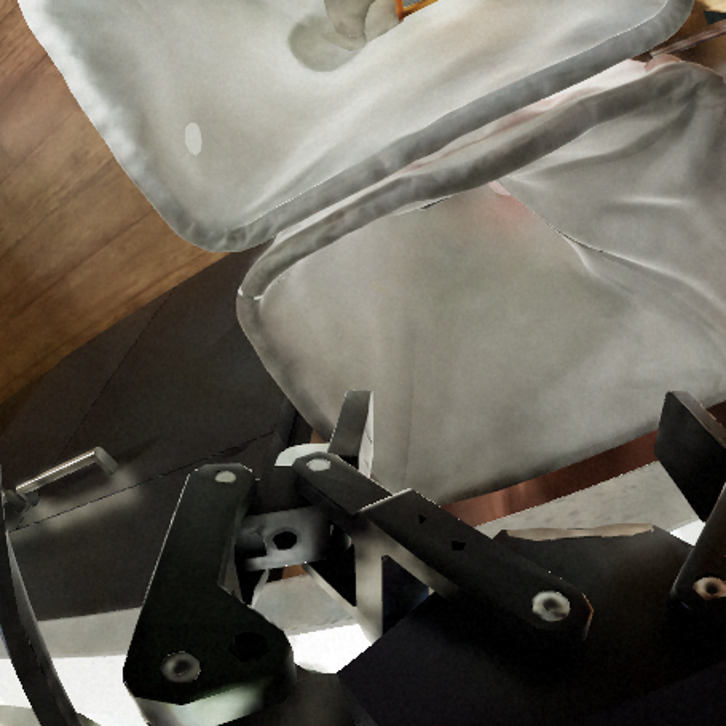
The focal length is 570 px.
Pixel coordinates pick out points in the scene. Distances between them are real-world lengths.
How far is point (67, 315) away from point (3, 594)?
139.9 centimetres

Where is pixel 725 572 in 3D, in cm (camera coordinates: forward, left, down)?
(7.0, -5.5, 3.3)

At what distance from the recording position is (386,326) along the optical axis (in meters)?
0.596

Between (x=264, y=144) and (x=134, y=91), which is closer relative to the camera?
(x=134, y=91)

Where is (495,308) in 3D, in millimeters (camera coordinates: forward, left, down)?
(609, -145, -59)

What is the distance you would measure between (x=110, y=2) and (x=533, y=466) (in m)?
0.501

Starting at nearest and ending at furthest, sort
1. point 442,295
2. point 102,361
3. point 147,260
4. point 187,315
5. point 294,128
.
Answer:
point 294,128, point 442,295, point 187,315, point 102,361, point 147,260

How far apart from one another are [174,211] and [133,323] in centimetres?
75.4

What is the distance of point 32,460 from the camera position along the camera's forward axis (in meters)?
0.743

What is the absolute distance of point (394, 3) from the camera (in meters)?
0.573

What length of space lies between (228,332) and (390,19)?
1.384ft

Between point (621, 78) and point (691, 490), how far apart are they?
0.300 meters

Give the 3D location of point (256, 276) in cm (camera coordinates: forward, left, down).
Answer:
(37.6, 7.2, -5.8)

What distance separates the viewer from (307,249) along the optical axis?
1.198 feet

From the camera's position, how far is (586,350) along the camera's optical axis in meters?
0.513

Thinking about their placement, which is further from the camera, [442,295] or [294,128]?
[442,295]

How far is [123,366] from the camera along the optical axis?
0.835 meters

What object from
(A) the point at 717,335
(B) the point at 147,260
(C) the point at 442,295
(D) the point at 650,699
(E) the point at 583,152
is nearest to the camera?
(D) the point at 650,699

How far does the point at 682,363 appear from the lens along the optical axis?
43.8 cm

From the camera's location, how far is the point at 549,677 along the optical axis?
0.065 metres

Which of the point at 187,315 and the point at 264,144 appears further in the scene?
the point at 187,315

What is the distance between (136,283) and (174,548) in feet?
4.029

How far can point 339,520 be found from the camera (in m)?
0.101
